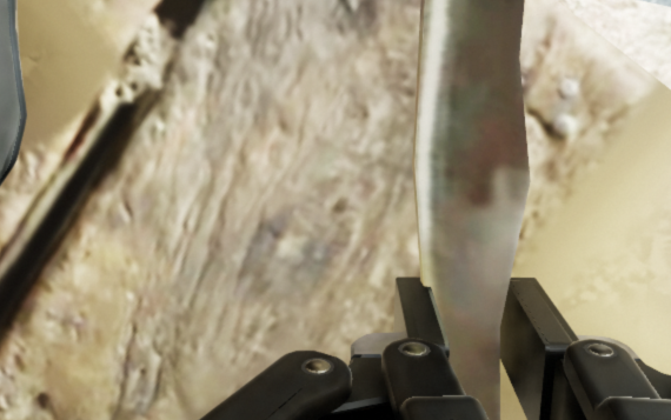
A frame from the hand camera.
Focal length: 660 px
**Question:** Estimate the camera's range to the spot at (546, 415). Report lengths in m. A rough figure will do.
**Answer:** about 0.14 metres

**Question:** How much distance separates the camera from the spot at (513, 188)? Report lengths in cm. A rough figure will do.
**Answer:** about 15 centimetres

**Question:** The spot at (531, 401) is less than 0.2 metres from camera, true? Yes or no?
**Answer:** yes

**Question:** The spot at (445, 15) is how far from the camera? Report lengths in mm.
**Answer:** about 144 millimetres

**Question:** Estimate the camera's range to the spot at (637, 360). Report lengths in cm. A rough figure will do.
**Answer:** about 14 centimetres

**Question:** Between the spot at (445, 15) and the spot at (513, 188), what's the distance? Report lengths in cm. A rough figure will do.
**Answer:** about 4 centimetres

